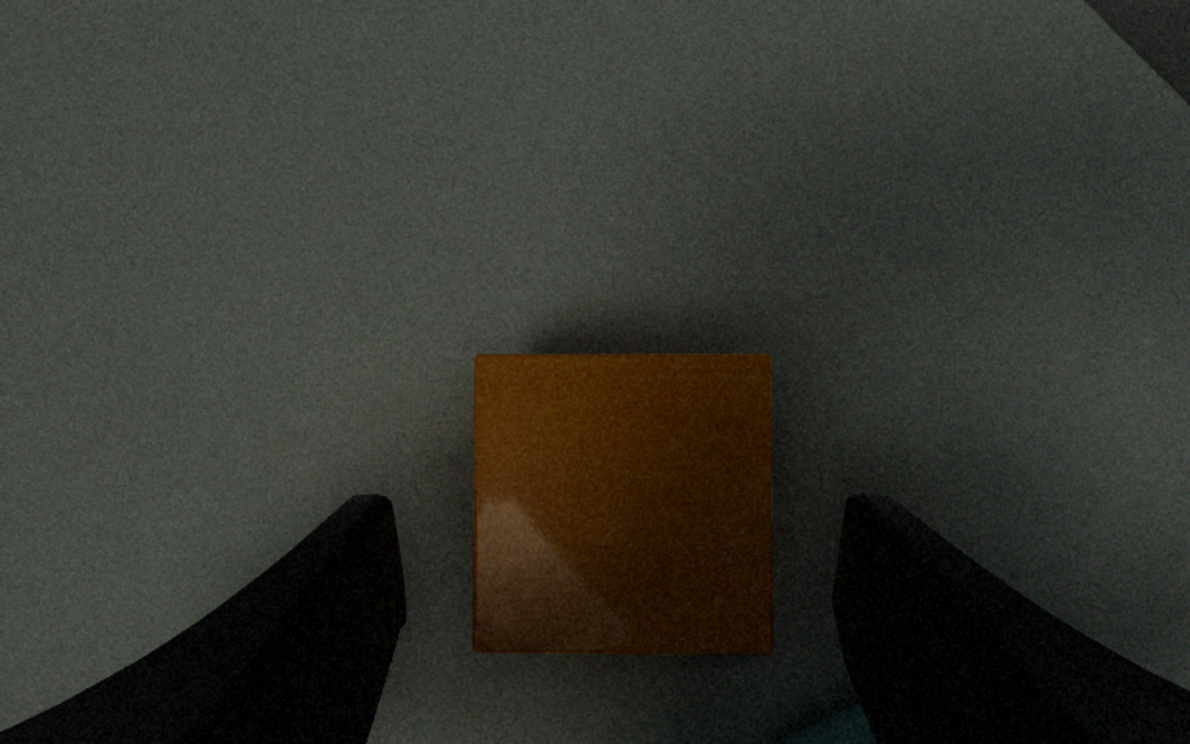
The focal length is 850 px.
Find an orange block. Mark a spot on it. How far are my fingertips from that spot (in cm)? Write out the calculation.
Where the fingertips would meet: pixel (620, 544), depth ≈ 12.6 cm
Orange block: pixel (665, 458), depth ≈ 11.2 cm
Forward = object depth - fingertip depth = 11.2 - 12.6 = -1.4 cm
Right of the fingertips ≈ 0.5 cm
Down from the fingertips ≈ -1.4 cm
Total distance = sqrt(forward^2 + right^2 + down^2) = sqrt((-1.4)^2 + 0.5^2 + (-1.4)^2) = 2.0 cm
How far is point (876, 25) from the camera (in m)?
0.153
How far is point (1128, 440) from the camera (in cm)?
14.9
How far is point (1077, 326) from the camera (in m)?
0.150
